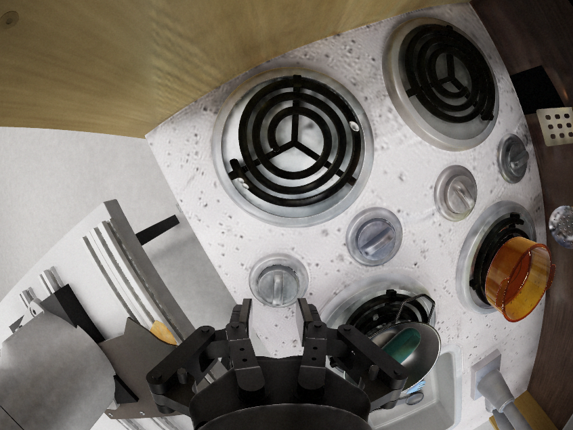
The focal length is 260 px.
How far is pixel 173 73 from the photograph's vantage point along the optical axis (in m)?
0.138

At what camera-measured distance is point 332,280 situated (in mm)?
233

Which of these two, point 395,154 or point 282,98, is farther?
point 395,154

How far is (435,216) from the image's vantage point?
0.729 feet

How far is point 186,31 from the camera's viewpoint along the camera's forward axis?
0.105m

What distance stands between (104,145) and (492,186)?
3.527 ft

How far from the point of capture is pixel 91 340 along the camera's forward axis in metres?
0.213

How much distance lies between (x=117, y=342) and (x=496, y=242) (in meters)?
0.414

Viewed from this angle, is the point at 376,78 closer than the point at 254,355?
No

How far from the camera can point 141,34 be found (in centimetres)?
8.7

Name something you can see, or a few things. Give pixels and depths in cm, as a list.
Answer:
- slotted spatula (546,135): 13.9 cm
- stove knob (283,281): 21.6 cm
- skimmer ladle (557,225): 16.0 cm
- orange clear pot (522,284): 21.5 cm

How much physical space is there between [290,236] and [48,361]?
0.285 m

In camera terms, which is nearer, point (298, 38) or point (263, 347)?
point (298, 38)

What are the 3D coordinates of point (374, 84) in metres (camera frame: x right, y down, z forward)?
(0.077, -0.113, 0.200)

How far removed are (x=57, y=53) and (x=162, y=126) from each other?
147 millimetres

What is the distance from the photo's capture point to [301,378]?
0.099m

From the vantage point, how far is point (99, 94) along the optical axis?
0.107m

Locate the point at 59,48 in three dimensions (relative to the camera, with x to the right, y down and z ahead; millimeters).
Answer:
(-85, -67, 59)
